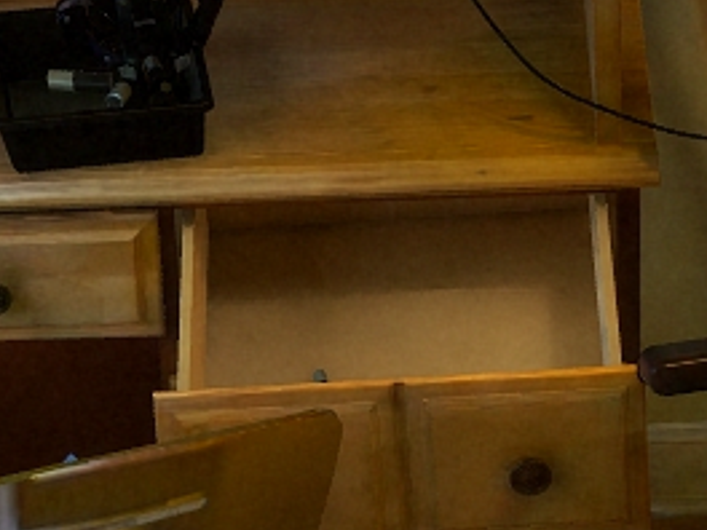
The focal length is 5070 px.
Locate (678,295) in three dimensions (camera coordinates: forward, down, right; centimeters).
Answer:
(467.1, 2.8, 30.0)

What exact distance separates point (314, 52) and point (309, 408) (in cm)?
41.4

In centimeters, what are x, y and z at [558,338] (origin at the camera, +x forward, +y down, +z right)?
(395.6, 5.7, 16.0)

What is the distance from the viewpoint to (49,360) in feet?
15.142

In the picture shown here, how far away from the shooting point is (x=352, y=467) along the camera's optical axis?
3.727m

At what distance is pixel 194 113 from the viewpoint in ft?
12.701

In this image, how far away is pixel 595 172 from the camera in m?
3.877

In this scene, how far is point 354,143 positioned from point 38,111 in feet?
0.829

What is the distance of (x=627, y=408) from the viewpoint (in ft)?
12.167

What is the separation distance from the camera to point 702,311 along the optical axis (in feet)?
15.359

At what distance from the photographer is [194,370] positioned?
3.805m

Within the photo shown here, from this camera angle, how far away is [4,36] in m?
3.984

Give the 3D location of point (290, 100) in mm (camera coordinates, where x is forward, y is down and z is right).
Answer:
(3955, -129, -49)

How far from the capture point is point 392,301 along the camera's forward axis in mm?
4013
